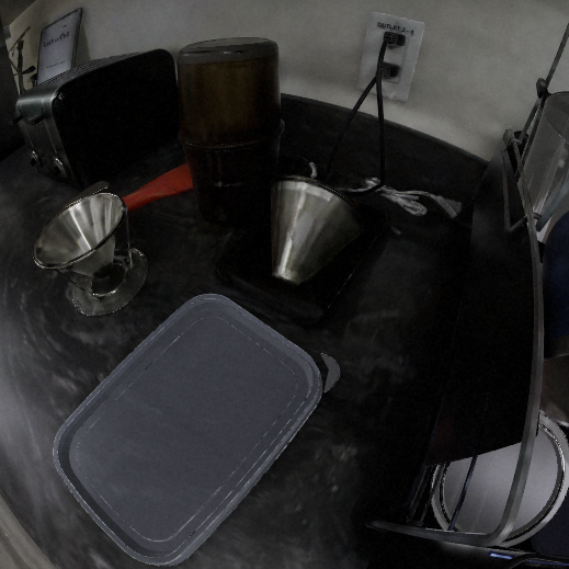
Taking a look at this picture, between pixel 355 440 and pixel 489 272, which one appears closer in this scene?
pixel 489 272

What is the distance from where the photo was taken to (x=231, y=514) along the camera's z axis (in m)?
0.17

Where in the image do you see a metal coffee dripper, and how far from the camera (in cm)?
[86,242], 28.7 cm

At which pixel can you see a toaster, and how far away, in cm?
(100,141), 39.1 cm

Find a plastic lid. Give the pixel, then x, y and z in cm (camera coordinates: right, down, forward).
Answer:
(147,479), at (-10.9, 14.6, 18.4)

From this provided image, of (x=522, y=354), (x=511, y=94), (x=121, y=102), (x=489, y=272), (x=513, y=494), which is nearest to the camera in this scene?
(x=513, y=494)

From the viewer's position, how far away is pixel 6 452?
17.8 cm

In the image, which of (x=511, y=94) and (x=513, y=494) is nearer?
(x=513, y=494)

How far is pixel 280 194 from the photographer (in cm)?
27.4

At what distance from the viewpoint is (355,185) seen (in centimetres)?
43.3

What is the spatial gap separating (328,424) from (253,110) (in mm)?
280

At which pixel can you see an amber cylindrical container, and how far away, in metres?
(243, 97), 0.235 metres

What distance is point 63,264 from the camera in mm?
215

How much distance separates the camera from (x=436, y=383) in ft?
0.80

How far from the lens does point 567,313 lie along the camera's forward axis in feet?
0.27

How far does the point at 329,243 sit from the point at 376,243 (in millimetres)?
107

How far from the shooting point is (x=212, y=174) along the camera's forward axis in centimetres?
29.5

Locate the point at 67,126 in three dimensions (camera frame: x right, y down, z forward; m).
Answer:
(-0.317, -0.234, 0.326)

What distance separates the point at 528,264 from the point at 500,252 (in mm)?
53

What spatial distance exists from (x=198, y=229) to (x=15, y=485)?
1.154ft

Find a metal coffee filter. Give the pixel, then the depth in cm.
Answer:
(319, 218), 26.0 cm

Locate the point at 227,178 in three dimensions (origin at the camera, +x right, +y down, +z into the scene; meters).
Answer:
(-0.059, -0.109, 0.297)
